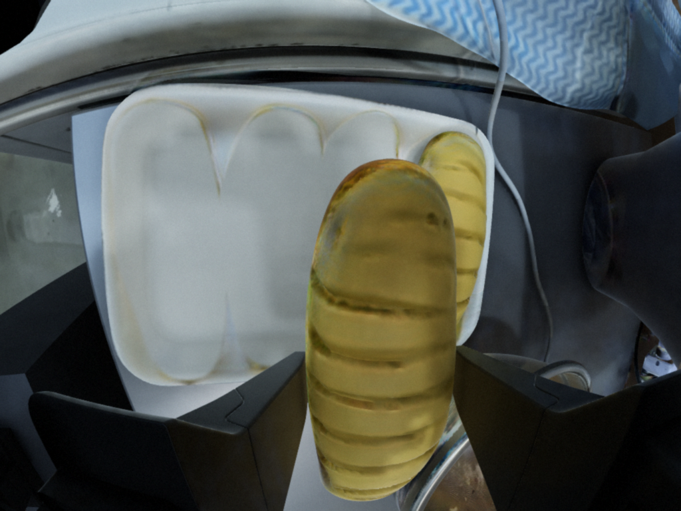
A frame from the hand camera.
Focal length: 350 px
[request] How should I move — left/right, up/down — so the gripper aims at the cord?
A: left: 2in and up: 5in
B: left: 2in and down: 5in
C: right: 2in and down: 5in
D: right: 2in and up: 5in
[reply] D
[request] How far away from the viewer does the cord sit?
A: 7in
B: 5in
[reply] B
